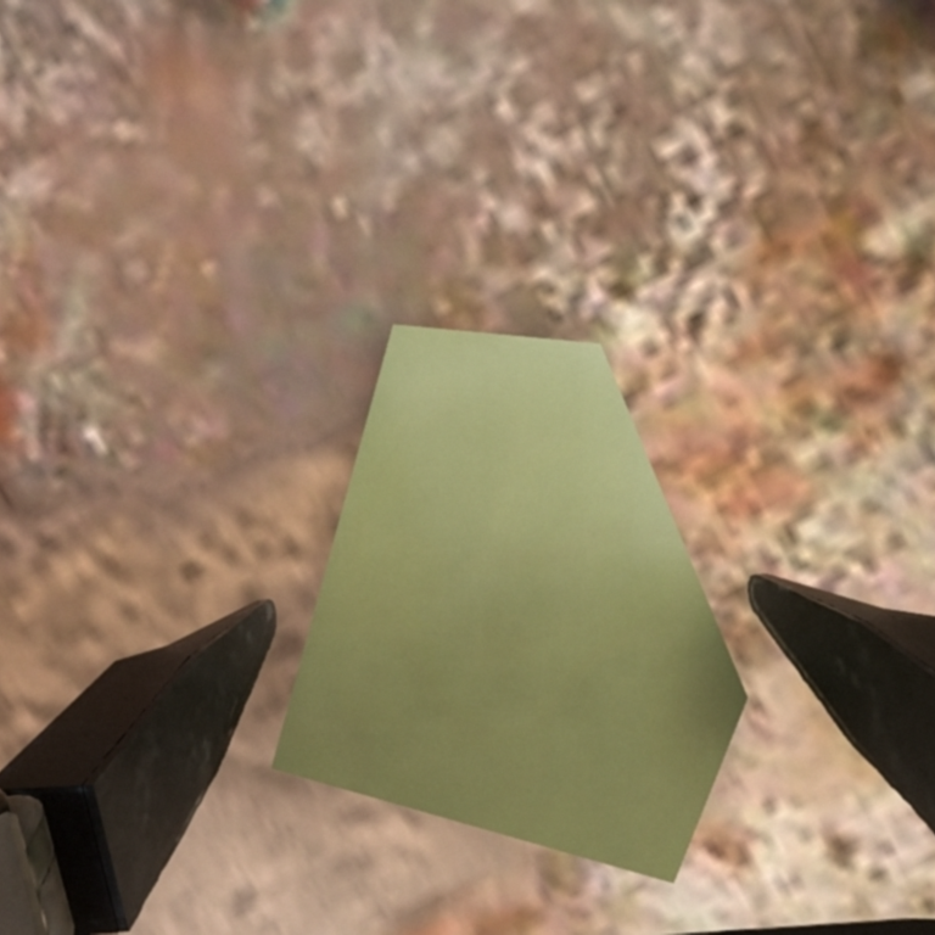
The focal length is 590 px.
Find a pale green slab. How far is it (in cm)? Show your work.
Location: (541, 619)
Opposite edges: (482, 828), (609, 366)
Apparent size = √((609 - 482)² + (828 - 366)²) = 479 px
True size ≈ 10.3 cm
Depth = focal length · true size / apparent size = 590 · 10.3 / 479 = 12.7 cm
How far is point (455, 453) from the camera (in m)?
0.124
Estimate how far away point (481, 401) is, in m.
0.124
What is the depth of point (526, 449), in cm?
12.4
